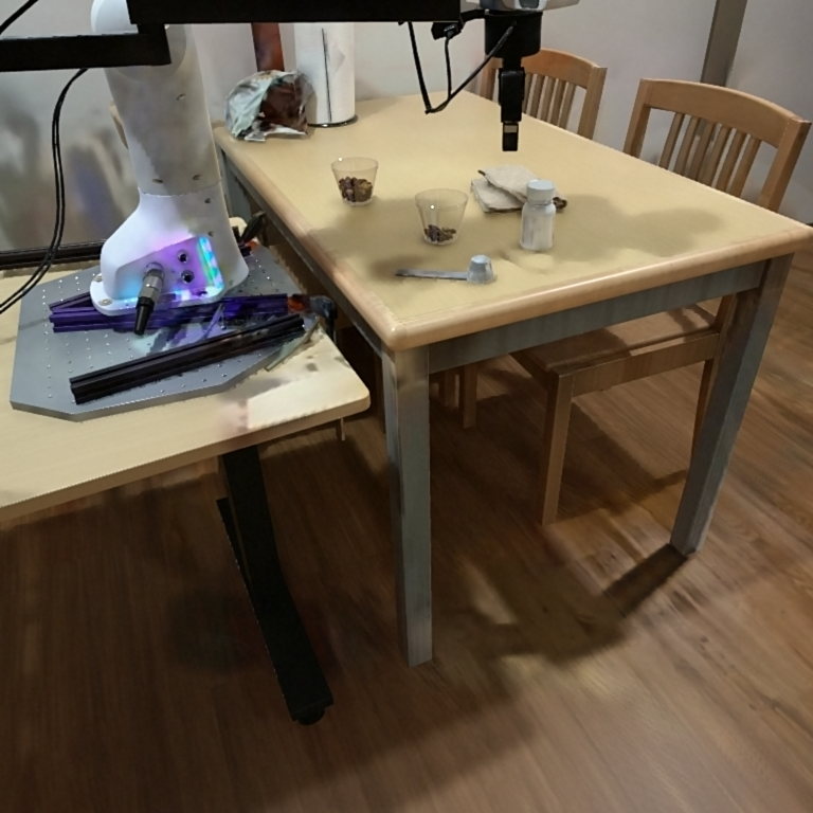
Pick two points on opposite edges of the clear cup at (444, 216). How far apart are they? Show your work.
Actual span ≈ 7.0 cm
Endpoints: (419, 216), (463, 216)
Span in pixels = 463 − 419 = 44 px
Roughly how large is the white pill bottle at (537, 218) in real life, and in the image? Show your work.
Actual span ≈ 7.7 cm
Endpoints: (536, 250), (539, 200)
Span in pixels = √((539 − 536)² + (250 − 200)²) = 50 px
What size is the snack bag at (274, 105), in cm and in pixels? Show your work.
Actual span ≈ 19.4 cm
Endpoints: (224, 105), (304, 105)
Span in pixels = 304 − 224 = 80 px
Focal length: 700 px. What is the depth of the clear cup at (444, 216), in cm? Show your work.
Distance from the camera = focal length × actual span / span in pixels = 700 × 7.0 / 44 = 111.4 cm
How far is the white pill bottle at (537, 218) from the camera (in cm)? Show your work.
Distance from the camera = focal length × actual span / span in pixels = 700 × 7.7 / 50 = 107.8 cm
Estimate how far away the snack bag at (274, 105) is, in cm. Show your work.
Distance from the camera = focal length × actual span / span in pixels = 700 × 19.4 / 80 = 169.7 cm
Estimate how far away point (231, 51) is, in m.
1.886
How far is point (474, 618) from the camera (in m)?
1.463
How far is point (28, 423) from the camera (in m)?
0.819
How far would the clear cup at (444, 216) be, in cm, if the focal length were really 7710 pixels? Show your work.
Distance from the camera = focal length × actual span / span in pixels = 7710 × 7.0 / 44 = 1226.6 cm
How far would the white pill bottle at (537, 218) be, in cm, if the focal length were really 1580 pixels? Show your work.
Distance from the camera = focal length × actual span / span in pixels = 1580 × 7.7 / 50 = 243.3 cm
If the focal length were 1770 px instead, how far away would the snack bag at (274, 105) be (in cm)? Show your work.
Distance from the camera = focal length × actual span / span in pixels = 1770 × 19.4 / 80 = 429.2 cm
